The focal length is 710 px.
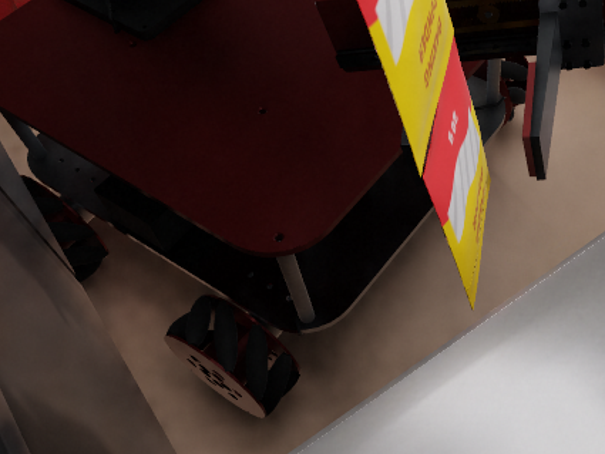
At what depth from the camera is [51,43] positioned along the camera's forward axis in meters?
1.058

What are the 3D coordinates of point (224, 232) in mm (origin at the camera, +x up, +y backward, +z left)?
(-8, -816, 80)

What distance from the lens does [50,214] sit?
115.2cm

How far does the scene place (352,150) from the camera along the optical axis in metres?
0.857

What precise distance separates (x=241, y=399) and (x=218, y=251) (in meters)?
0.208

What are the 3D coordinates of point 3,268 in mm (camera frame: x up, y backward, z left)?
(-33, -591, 218)

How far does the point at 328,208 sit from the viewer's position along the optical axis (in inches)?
31.93

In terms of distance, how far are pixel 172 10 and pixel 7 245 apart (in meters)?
0.487

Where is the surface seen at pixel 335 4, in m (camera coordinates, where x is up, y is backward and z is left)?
(0.101, -0.335, -0.017)

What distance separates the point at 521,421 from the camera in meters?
0.183

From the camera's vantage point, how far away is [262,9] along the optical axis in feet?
3.409

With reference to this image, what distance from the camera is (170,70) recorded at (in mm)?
990

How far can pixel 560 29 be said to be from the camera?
0.961 ft

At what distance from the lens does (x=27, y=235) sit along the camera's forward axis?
2.698 feet
